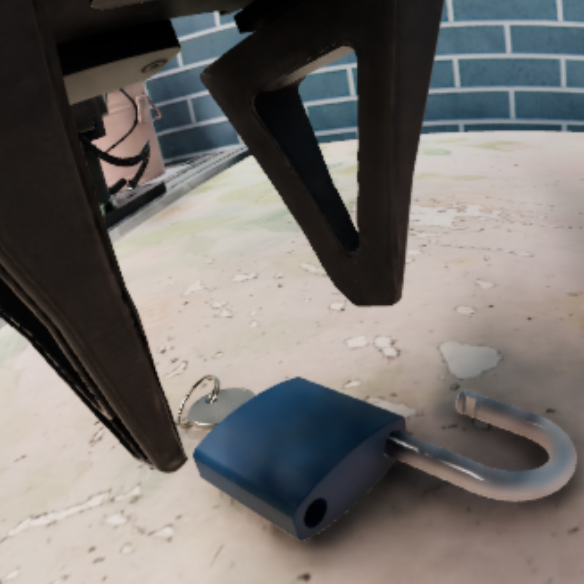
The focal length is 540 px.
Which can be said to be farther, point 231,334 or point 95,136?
point 95,136

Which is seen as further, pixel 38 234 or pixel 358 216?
pixel 358 216

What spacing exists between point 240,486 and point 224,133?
0.664 meters

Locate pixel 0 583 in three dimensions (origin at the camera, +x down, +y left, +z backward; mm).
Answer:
(66, 76, -108)

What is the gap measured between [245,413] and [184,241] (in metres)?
0.228

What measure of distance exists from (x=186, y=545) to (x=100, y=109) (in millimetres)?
389

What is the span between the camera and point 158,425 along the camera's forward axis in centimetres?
7.9

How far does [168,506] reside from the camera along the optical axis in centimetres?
12.2

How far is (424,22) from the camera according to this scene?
99 millimetres

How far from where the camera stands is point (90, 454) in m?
0.149

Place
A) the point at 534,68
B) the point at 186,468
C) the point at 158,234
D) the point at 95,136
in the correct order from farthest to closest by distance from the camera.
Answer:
the point at 534,68, the point at 95,136, the point at 158,234, the point at 186,468

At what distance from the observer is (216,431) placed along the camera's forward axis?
0.398ft

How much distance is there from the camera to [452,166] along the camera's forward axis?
39.9 cm

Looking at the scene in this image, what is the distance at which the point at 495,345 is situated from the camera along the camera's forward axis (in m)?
0.157

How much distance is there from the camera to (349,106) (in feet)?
2.138

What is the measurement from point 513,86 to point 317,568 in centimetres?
62.5

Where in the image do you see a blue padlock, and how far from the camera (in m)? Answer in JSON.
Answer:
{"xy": [311, 440], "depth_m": 0.110}

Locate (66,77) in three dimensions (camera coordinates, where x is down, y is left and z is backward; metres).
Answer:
(-0.045, 0.045, -0.099)
